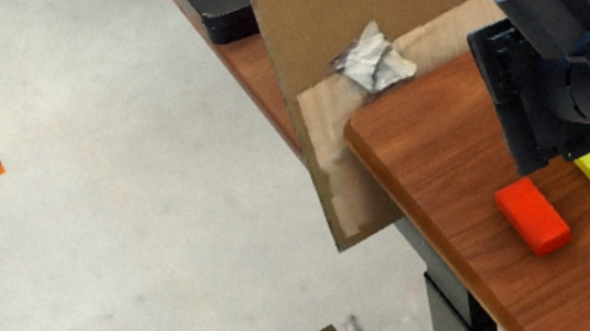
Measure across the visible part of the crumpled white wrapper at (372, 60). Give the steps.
Actual size: about 4.8 cm
Opposite edges: (353, 41), (393, 82)
Size in pixels = sqrt((393 - 353)^2 + (82 - 41)^2) = 57 px
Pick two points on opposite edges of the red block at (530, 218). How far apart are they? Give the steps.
Actual size: about 3.0 cm
Opposite edges: (517, 229), (548, 204)
Size in pixels = sqrt((548 - 517)^2 + (229 - 204)^2) = 40 px
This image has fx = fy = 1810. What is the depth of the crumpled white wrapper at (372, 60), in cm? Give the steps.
Distance = focal length * actual size / size in pixels = 1810 * 4.8 / 57 = 152.4 cm
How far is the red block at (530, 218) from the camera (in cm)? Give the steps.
Distance = focal length * actual size / size in pixels = 1810 * 3.0 / 40 = 135.8 cm
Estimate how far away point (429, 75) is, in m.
1.455
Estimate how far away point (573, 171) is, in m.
1.370
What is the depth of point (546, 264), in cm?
131.7
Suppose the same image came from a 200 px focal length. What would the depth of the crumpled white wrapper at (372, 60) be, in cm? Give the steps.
Distance = focal length * actual size / size in pixels = 200 * 4.8 / 57 = 16.8 cm
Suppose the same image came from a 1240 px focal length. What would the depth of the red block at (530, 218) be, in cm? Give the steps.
Distance = focal length * actual size / size in pixels = 1240 * 3.0 / 40 = 93.0 cm
